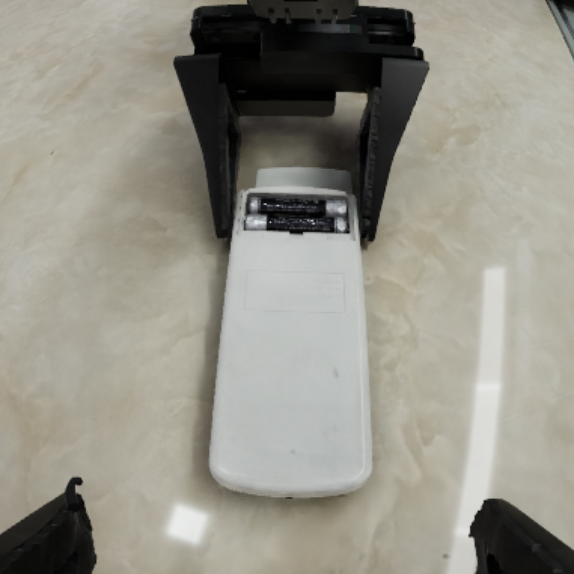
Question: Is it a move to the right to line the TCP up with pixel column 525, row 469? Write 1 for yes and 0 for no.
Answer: 1

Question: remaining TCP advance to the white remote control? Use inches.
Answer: Something like 3.0 inches.

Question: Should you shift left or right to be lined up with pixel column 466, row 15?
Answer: Should be right.

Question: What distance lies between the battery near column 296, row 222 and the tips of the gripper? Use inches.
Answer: About 5.2 inches straight-line.

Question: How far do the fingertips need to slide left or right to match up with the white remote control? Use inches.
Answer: It comes to 0.1 inches right.

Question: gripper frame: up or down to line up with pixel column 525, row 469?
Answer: Move down.

